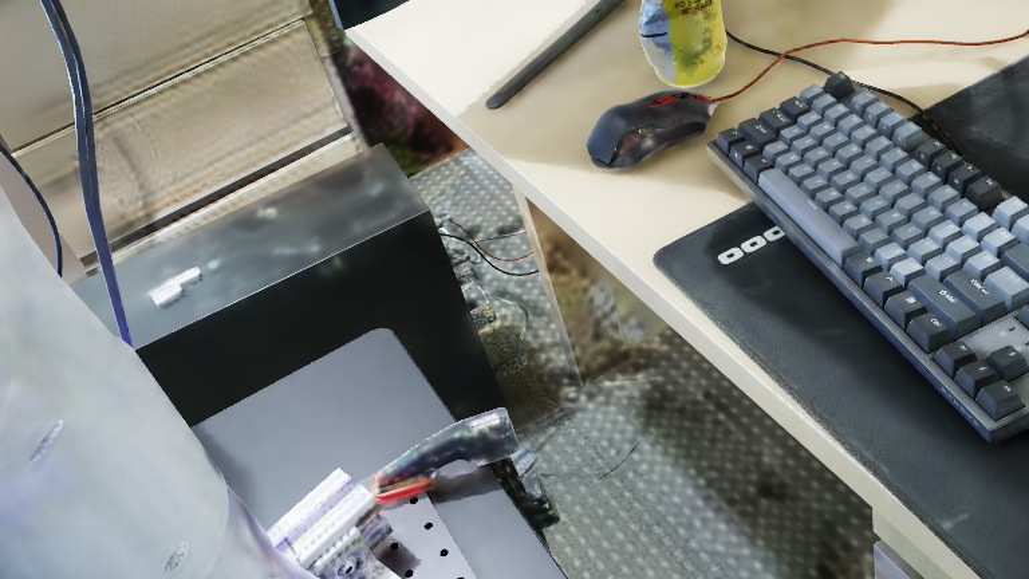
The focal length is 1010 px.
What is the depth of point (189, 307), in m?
1.449
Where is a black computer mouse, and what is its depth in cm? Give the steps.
Pixel: (662, 118)
Endpoints: (587, 147), (718, 103)
Size in pixels = sqrt((718 - 587)**2 + (147 - 103)**2) = 138 px
Physical size ~ 12.2 cm
Distance from the camera = focal length * physical size / size in pixels = 1010 * 12.2 / 138 = 89.3 cm
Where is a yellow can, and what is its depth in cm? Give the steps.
Pixel: (679, 54)
Endpoints: (642, 44), (725, 44)
Size in pixels = 725 - 642 = 83 px
Physical size ~ 7.6 cm
Distance from the camera = focal length * physical size / size in pixels = 1010 * 7.6 / 83 = 92.5 cm
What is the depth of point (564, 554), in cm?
151.9
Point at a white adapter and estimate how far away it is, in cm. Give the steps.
Pixel: (165, 298)
Endpoints: (155, 301), (200, 271)
Size in pixels = sqrt((200 - 155)**2 + (301 - 271)**2) = 54 px
Physical size ~ 7.7 cm
Distance from the camera = focal length * physical size / size in pixels = 1010 * 7.7 / 54 = 144.0 cm
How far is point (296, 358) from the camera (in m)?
1.522
